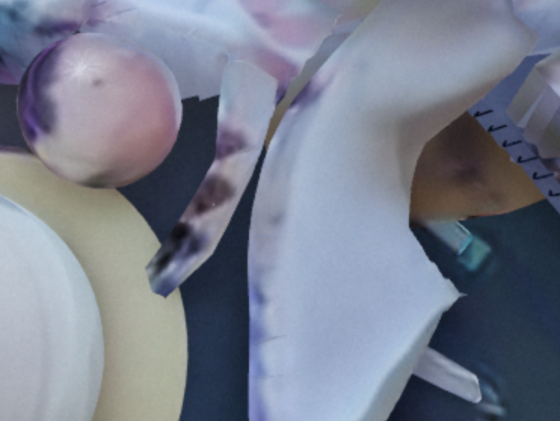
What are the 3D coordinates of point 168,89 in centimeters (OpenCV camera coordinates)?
(-3.1, -3.4, 10.7)

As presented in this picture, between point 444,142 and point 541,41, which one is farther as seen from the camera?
point 444,142

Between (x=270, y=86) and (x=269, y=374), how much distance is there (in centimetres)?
6.6

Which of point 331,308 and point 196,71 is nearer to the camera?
point 331,308

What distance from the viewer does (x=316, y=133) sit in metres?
0.10

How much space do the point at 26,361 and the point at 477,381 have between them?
0.10 m

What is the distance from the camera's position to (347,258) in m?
0.10

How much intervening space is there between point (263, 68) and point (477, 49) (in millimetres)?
55

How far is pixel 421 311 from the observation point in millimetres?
102

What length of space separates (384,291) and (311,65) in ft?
0.27

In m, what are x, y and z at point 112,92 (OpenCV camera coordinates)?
(-0.043, -0.030, 0.099)

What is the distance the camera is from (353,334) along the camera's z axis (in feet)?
0.30

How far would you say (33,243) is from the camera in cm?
8.5

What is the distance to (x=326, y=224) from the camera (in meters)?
0.10

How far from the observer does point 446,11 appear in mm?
97

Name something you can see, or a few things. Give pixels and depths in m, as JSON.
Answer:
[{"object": "pink pincushion", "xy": [65, 94], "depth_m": 0.099}, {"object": "white fabric scrap", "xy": [305, 269], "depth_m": 0.092}]

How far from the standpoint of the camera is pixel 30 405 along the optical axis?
0.221ft
